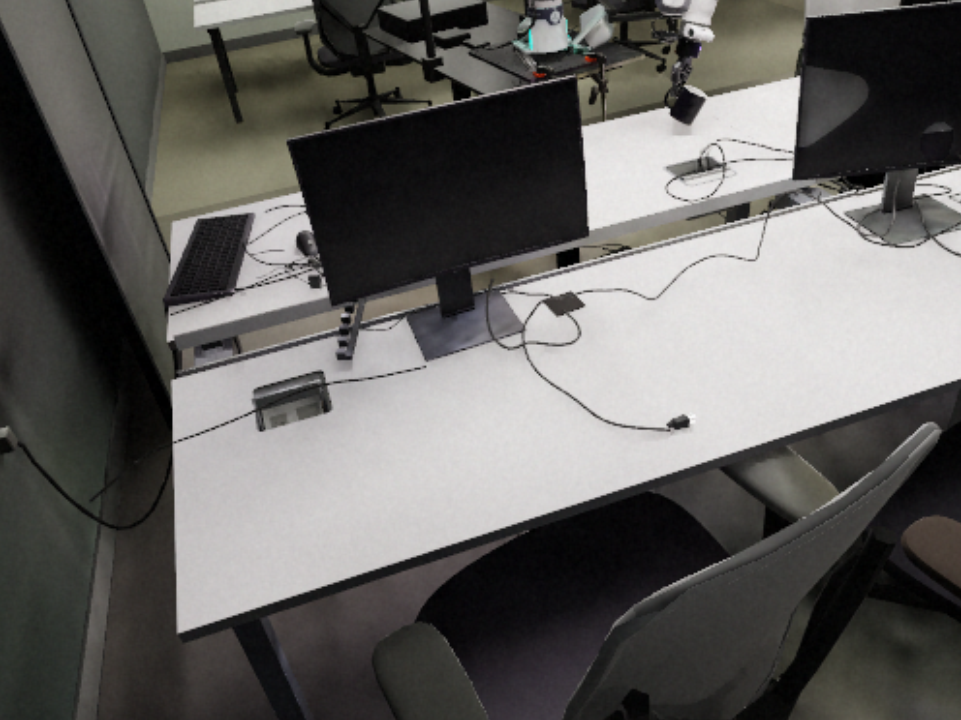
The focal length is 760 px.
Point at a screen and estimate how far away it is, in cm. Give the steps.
Position in the image: (407, 200)
Endpoints: (320, 258), (586, 199)
Apparent span = √((586 − 320)² + (258 − 199)²) = 272 px
Actual span ≈ 56.8 cm
Depth = focal length × actual span / apparent span = 760 × 56.8 / 272 = 158.7 cm
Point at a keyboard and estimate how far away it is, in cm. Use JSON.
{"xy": [223, 254], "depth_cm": 206.1}
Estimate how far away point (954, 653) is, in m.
1.71
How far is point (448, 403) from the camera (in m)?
1.48
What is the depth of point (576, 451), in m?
1.34
